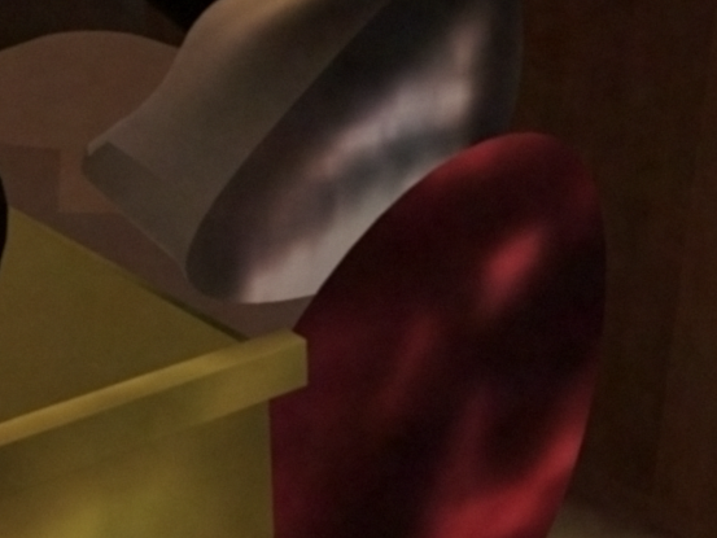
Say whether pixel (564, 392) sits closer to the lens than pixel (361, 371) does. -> no
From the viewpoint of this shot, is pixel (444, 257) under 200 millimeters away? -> no
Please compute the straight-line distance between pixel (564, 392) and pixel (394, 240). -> 117 millimeters
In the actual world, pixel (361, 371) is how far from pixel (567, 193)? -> 100 millimeters
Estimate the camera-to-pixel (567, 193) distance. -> 440 millimeters
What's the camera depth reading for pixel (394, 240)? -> 392 millimeters
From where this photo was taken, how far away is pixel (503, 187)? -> 418 millimeters
